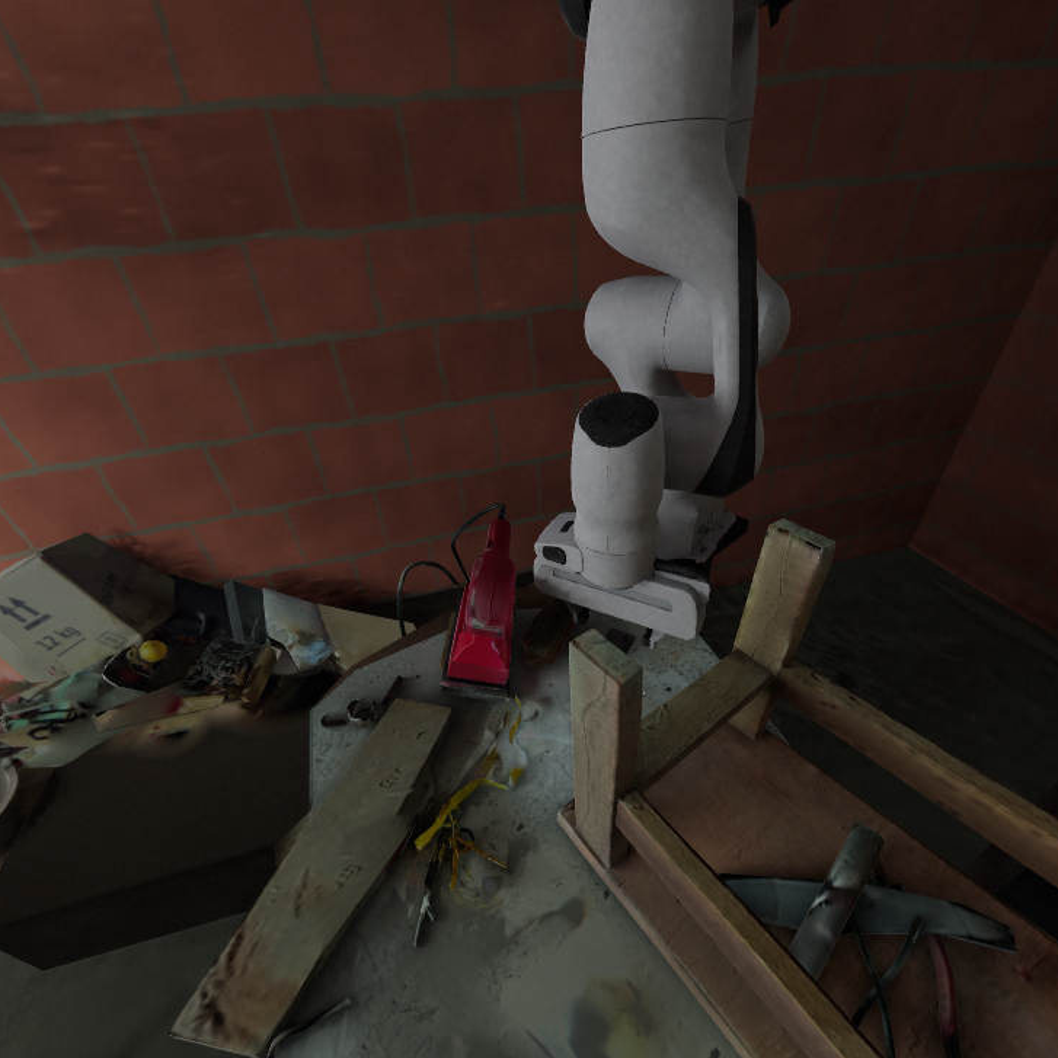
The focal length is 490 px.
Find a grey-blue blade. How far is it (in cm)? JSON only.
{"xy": [972, 924], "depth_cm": 36.5}
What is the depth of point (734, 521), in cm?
84.4
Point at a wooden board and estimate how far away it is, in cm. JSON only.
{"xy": [297, 898], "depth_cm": 43.6}
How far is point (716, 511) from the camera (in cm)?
81.9
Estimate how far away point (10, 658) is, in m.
1.23
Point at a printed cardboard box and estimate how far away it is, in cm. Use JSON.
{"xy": [80, 623], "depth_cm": 121.5}
